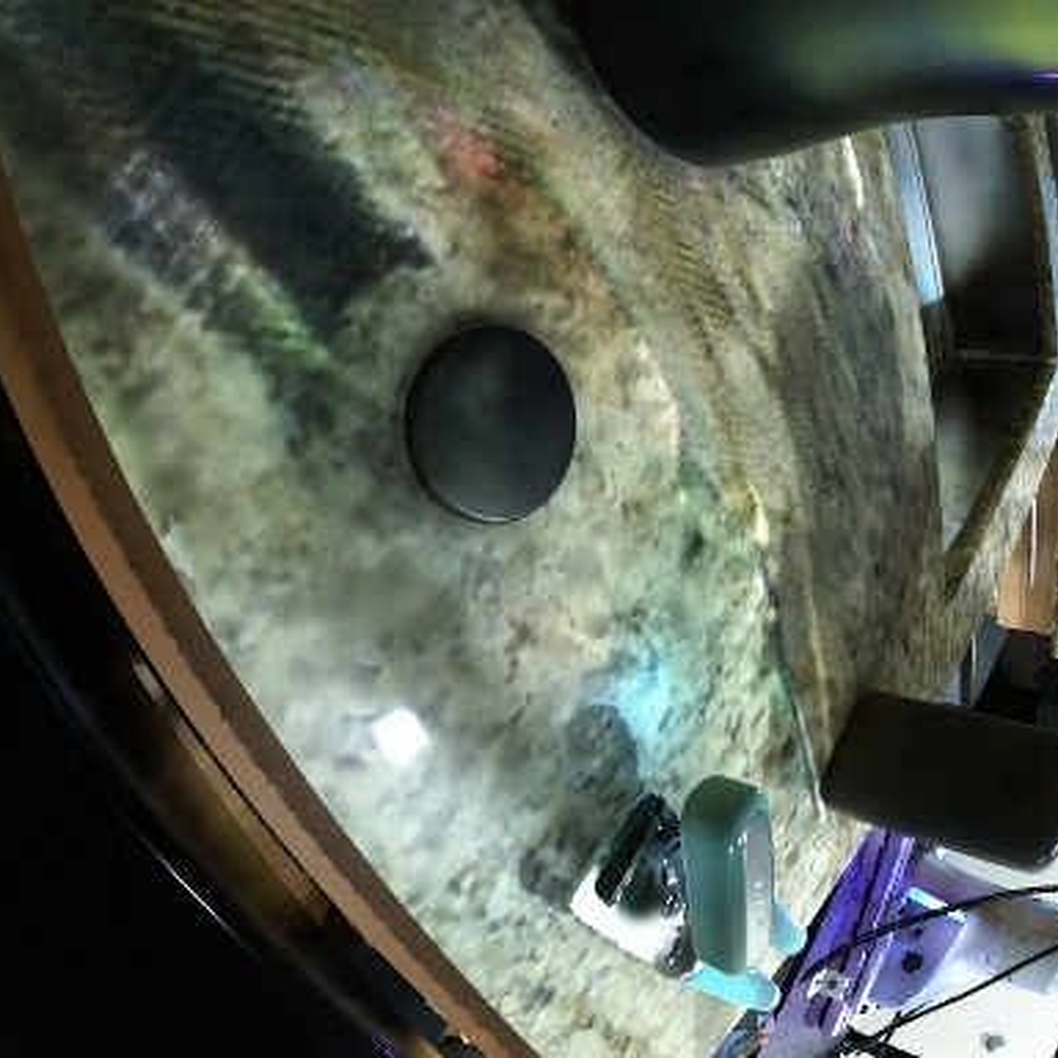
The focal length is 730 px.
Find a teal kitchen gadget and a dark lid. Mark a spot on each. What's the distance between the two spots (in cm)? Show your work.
Teal kitchen gadget: at (690, 869), depth: about 21.2 cm
Dark lid: at (494, 450), depth: about 17.1 cm
Offset in the image plane: about 13.7 cm
Depth offset = 21.2 - 17.1 = 4.1 cm
Distance = sqrt(offset in the image plane^2 + depth offset^2) = sqrt(13.7^2 + 4.1^2) = 14.3 cm
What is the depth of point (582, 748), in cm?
21.6
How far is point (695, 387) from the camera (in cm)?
23.4
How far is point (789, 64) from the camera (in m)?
0.153
